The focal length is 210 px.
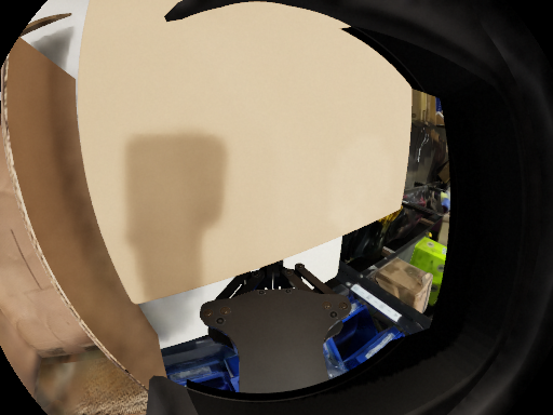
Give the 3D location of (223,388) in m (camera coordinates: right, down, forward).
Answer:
(-0.113, 0.381, 0.324)

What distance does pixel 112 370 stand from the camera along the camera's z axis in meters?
0.170

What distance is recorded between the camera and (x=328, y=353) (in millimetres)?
377

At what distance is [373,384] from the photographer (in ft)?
0.038

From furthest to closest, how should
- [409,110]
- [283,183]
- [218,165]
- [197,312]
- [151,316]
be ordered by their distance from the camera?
[197,312]
[151,316]
[409,110]
[283,183]
[218,165]

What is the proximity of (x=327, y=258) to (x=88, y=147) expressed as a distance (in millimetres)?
404

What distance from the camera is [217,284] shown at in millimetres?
286

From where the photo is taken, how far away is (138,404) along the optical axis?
5.37 inches

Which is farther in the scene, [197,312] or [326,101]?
[197,312]

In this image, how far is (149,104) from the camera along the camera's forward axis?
72mm

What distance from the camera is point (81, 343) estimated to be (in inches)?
6.98

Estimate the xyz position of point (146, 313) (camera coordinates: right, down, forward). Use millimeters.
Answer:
(-185, 151, 237)

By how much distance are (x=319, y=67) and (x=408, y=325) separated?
20.38 inches

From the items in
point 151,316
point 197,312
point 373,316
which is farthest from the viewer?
point 373,316

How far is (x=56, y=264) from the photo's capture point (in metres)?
0.073

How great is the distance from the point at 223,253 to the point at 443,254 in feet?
2.985

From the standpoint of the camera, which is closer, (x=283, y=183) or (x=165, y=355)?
(x=283, y=183)

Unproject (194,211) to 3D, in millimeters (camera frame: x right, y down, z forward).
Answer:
(-40, 2, 99)

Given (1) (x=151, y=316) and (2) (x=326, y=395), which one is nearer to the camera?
(2) (x=326, y=395)

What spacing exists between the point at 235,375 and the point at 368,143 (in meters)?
0.402

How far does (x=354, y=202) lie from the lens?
163mm

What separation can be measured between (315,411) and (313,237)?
0.140m

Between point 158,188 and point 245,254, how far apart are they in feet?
0.207
